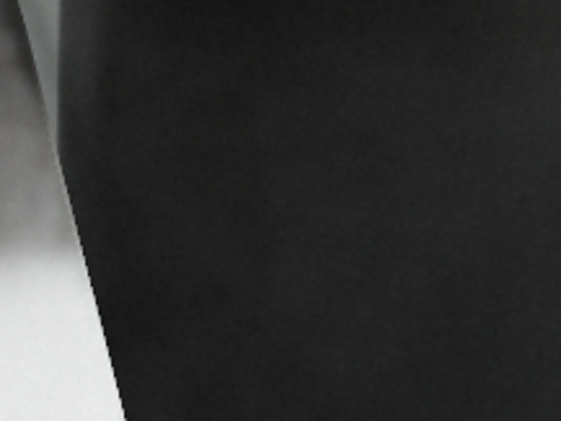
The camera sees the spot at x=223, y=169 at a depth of 742 mm.
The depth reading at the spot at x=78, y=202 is 739 mm.
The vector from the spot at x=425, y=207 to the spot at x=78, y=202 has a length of 74 mm.
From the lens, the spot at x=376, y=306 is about 773 mm away.
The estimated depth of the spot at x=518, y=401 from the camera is 799 mm.
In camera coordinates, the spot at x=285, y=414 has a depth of 783 mm.
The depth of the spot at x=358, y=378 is 783 mm.
